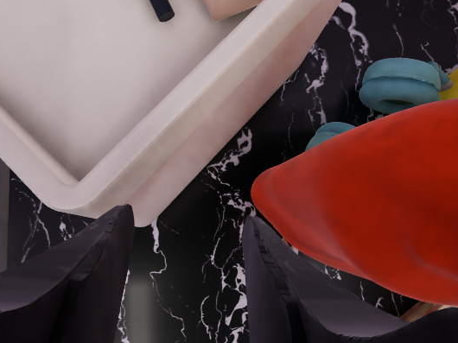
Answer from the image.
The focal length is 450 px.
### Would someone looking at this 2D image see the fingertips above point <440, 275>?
Yes.

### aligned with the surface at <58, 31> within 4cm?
No.

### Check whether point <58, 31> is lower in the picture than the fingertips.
No.

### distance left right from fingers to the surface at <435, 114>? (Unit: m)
Right by 0.092m.

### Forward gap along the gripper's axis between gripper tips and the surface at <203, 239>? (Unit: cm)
16.0cm.

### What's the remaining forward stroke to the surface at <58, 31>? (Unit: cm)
13.4cm.

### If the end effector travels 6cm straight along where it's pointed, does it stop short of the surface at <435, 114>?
No.

